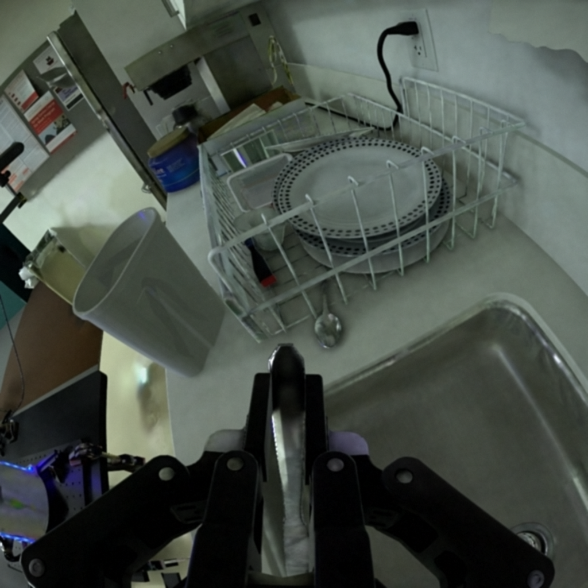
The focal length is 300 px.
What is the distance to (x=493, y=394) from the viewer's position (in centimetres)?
37.9

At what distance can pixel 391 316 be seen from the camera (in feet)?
1.231

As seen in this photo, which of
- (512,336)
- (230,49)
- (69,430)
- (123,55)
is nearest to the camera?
(512,336)

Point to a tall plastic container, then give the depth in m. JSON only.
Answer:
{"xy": [172, 305], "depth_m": 0.350}

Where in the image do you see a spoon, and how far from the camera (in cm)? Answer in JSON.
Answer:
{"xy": [325, 325], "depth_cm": 39.6}

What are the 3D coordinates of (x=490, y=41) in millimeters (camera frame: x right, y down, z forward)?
(258, -332, 231)

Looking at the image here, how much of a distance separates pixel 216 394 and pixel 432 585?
43.3 centimetres

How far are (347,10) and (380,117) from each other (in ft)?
0.939

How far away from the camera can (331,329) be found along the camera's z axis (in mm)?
391

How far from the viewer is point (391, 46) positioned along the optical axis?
0.425 m

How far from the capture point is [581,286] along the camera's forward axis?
28.2cm

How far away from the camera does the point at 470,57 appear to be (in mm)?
283

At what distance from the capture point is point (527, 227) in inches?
14.00

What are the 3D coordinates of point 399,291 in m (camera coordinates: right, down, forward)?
(0.145, -0.003, 0.391)

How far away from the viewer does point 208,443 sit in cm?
8.2

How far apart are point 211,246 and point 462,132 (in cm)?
44.0

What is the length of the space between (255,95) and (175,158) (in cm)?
39.0

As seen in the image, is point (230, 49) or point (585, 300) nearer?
point (585, 300)

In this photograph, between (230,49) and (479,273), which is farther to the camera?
(230,49)
